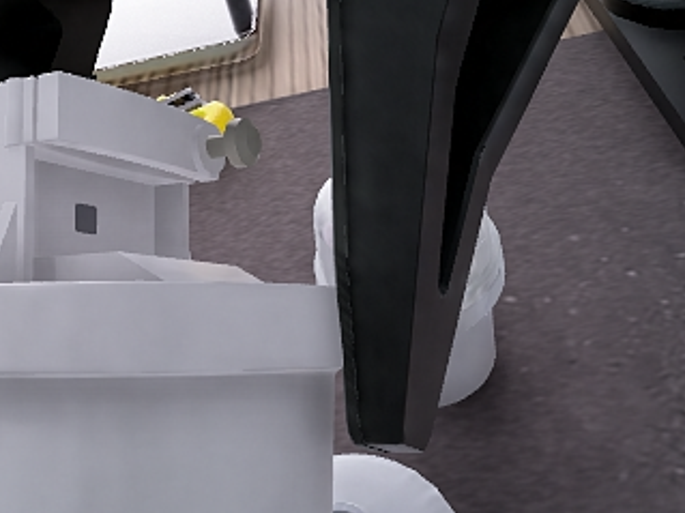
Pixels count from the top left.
depth of point [351, 200] (centimeters) = 8.2
nearest to cam (point [452, 488]|point [271, 436]) = point [271, 436]
Distance (point [54, 363], point [452, 488]) (centimeters) = 19.5
